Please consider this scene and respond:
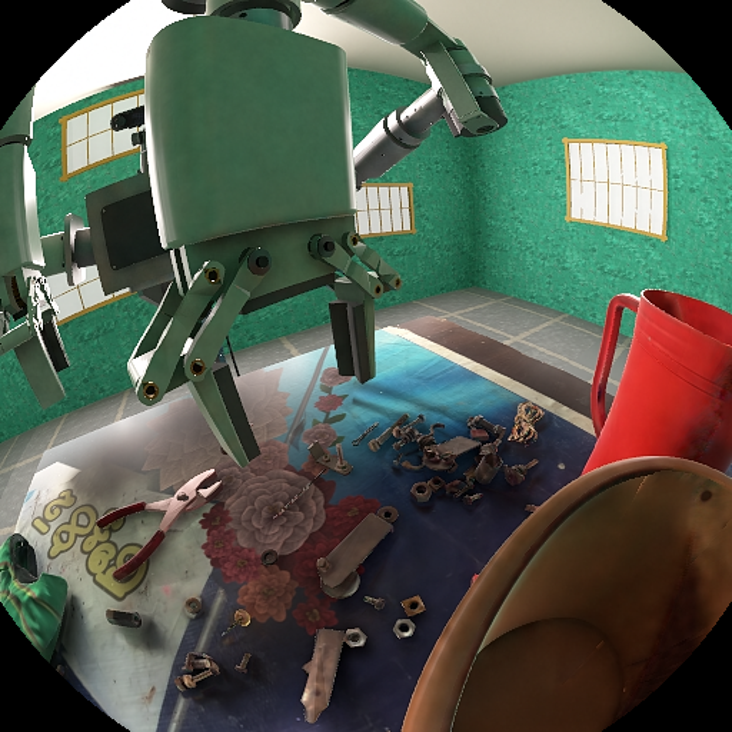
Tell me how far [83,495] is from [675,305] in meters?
0.66

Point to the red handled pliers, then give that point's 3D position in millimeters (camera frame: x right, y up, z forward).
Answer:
(190, 492), at (-180, -130, 253)

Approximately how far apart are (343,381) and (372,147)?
379mm

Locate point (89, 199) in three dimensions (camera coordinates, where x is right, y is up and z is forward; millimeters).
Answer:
(-544, 328, 342)

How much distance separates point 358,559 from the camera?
186mm

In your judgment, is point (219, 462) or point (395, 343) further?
point (395, 343)

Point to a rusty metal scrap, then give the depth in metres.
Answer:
(329, 659), 0.120 metres

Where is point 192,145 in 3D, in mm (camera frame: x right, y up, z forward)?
(-56, 71, 67)

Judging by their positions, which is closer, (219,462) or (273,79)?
(273,79)

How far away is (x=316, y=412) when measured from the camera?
38.1cm

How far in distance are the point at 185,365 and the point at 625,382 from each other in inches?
9.88

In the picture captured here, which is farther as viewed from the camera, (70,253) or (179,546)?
(70,253)

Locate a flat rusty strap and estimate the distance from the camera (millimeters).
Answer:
(371, 533), 210 millimeters

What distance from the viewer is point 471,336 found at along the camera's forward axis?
548 mm

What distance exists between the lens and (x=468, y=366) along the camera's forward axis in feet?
1.47

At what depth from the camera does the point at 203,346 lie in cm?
9.6

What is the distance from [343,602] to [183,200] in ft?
0.81

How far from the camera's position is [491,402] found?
36.3cm

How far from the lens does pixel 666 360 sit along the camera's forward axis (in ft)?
0.35

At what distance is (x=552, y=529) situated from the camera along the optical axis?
7.1 cm
